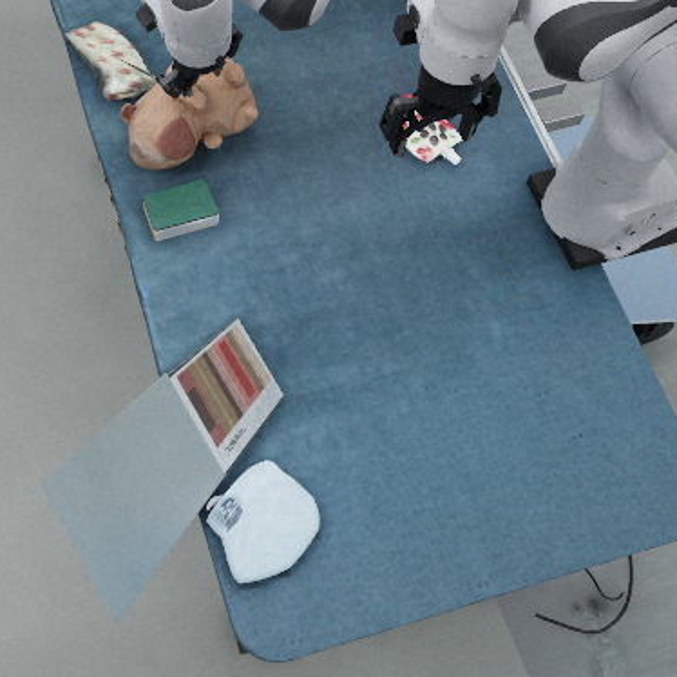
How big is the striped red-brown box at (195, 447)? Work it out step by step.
Physical size ≈ 36.7 cm
Edge pixels: (77, 554), (274, 378)
Size in pixels = √((274 − 77)² + (554 − 378)²) = 264 px
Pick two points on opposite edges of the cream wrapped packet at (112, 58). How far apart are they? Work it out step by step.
Physical size ≈ 8.0 cm
Edge pixels: (93, 70), (132, 46)
Size in pixels = √((132 − 93)² + (70 − 46)²) = 46 px
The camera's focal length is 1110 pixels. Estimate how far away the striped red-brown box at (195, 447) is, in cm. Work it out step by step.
Depth = focal length × physical size ÷ size in pixels = 1110 × 36.7 ÷ 264 = 154.3 cm
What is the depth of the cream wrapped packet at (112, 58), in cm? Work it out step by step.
Depth = focal length × physical size ÷ size in pixels = 1110 × 8.0 ÷ 46 = 193.0 cm
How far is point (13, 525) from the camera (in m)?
2.26
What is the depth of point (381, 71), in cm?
187.7
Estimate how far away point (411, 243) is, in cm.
172.1
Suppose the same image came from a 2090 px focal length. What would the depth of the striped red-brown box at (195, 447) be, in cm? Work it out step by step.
Depth = focal length × physical size ÷ size in pixels = 2090 × 36.7 ÷ 264 = 290.5 cm
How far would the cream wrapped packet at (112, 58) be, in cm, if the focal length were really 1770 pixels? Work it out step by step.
Depth = focal length × physical size ÷ size in pixels = 1770 × 8.0 ÷ 46 = 307.8 cm
